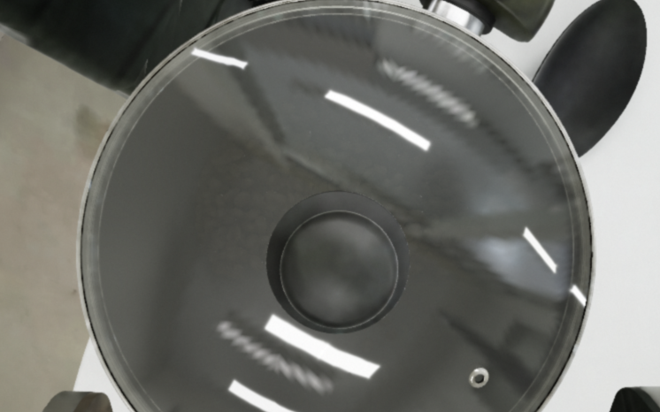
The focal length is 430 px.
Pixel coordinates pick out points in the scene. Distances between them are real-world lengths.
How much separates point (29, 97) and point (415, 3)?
107.5 cm

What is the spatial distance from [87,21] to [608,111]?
0.372 m

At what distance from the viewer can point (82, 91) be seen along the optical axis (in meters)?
1.037

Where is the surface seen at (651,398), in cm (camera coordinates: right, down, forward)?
(5.0, 3.0, 6.7)

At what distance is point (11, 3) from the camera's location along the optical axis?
243mm

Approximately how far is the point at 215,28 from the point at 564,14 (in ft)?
0.848

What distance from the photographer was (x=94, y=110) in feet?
3.406

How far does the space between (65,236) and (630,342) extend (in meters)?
1.129

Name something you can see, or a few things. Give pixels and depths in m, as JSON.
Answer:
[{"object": "glass pot lid", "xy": [224, 284], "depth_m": 0.187}]

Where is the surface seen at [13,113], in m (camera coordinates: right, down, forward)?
(-0.763, -0.223, 1.038)

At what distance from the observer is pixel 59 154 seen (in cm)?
104.0

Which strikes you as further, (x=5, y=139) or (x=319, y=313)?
(x=5, y=139)

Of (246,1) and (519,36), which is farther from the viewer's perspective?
(246,1)

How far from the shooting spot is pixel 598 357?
12.61 inches

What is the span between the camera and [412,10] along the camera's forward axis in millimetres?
202

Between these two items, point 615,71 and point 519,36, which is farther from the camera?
point 615,71

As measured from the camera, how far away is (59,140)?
3.411 feet

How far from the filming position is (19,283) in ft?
3.436
